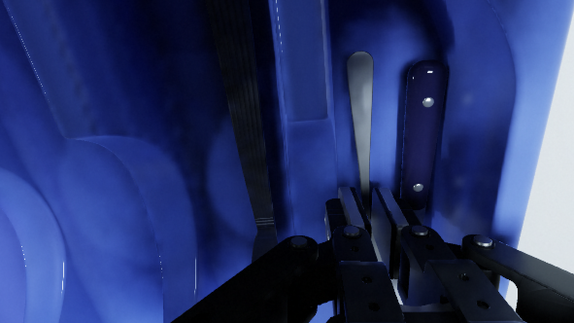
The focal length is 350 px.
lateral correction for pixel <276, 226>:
left
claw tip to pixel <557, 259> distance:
5 in
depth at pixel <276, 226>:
7 in
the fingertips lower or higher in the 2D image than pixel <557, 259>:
higher
